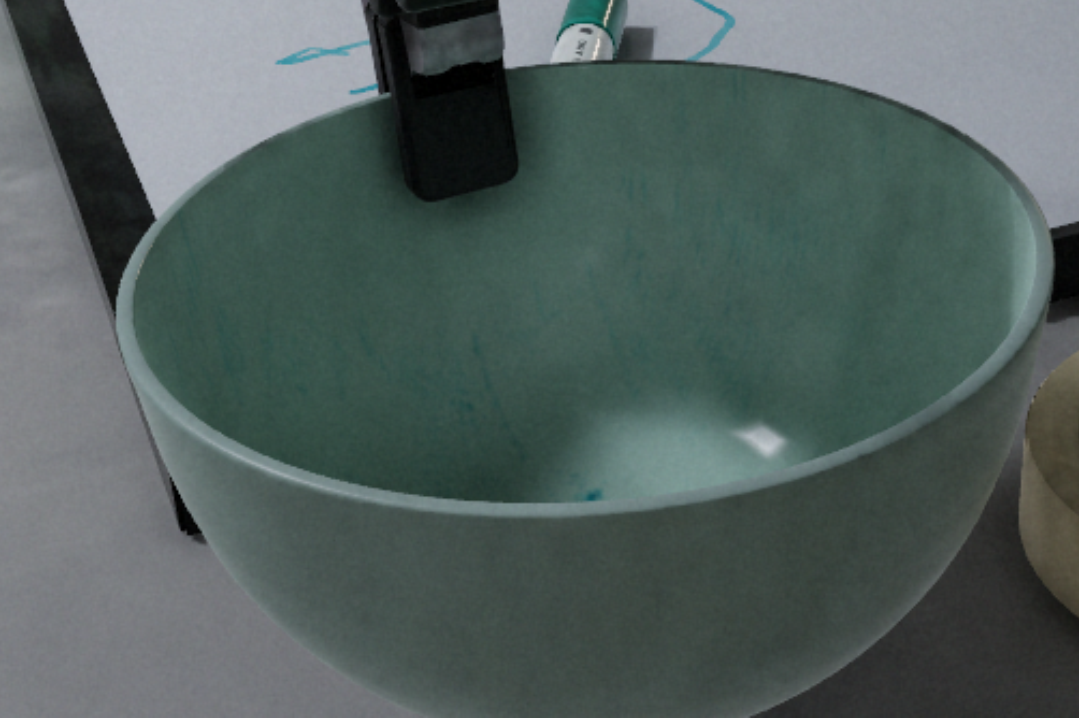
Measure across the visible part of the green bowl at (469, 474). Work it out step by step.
True size ≈ 13.0 cm
Edge pixels: (135, 389), (1029, 389)
Apparent size = 1029 - 135 = 894 px
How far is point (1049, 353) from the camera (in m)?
0.503
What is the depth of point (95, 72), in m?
0.670
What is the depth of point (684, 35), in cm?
65.0
